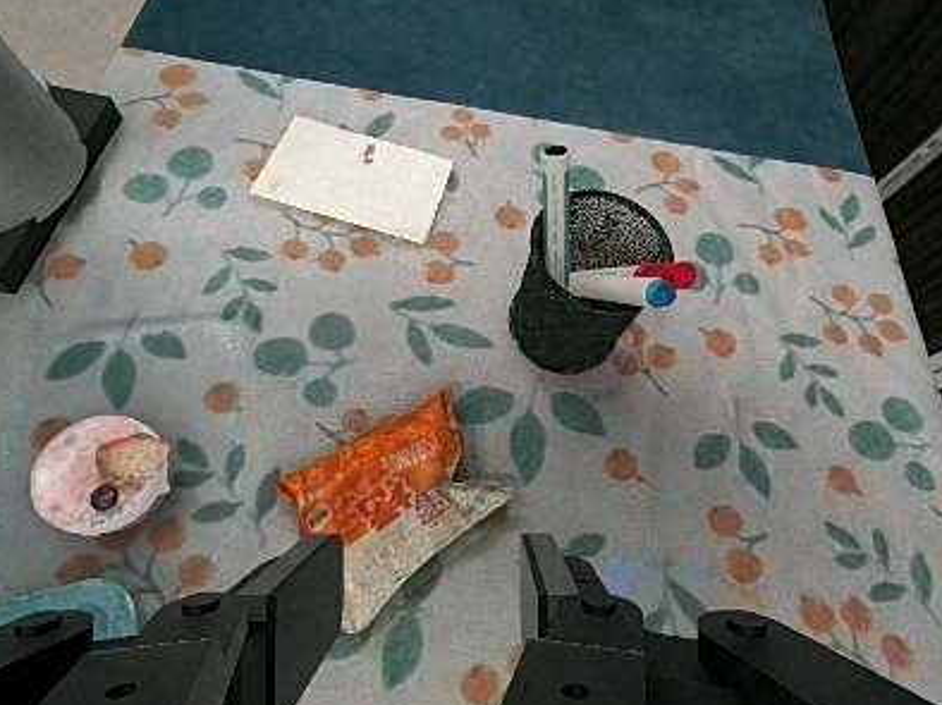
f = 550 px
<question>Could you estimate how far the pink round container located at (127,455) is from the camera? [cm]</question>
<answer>It's about 30.0 cm away.</answer>
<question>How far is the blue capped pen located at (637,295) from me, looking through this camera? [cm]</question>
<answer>I'd say 29.6 cm.</answer>
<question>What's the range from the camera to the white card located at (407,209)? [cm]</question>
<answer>43.8 cm from the camera.</answer>
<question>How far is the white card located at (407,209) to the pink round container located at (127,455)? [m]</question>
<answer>It's about 0.257 m.</answer>
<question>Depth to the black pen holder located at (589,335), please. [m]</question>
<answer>Depth: 0.345 m.</answer>
